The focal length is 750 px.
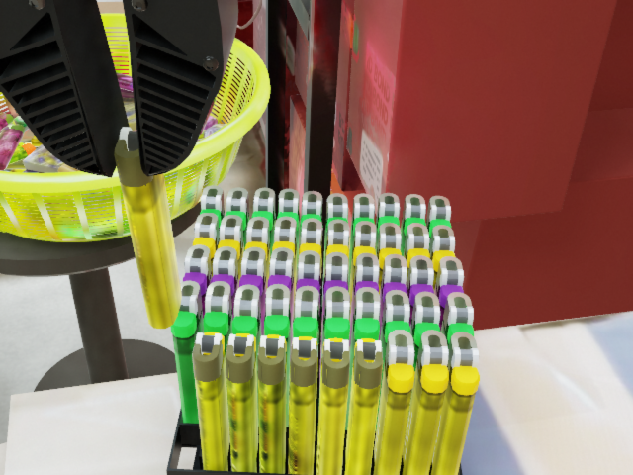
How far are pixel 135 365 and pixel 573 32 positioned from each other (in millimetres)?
715

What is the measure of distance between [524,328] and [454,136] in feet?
1.348

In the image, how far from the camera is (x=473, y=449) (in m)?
0.343

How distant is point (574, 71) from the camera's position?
77.2 cm

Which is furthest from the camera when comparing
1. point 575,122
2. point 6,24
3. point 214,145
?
point 575,122

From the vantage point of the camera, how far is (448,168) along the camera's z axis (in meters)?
0.813

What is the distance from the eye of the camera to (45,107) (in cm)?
19.6

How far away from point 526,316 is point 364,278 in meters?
0.807

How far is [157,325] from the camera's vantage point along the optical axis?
263 mm

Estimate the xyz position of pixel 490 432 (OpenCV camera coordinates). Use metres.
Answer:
(0.081, 0.091, 0.351)

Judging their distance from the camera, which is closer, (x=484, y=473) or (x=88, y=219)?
(x=484, y=473)

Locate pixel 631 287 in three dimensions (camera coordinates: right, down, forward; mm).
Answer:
(450, 71, 1074)

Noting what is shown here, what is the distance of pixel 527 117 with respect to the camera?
79.4 centimetres

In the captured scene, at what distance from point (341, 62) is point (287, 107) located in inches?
12.94

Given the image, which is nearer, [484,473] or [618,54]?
[484,473]

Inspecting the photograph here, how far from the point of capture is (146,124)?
0.663ft

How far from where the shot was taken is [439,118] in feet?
2.536
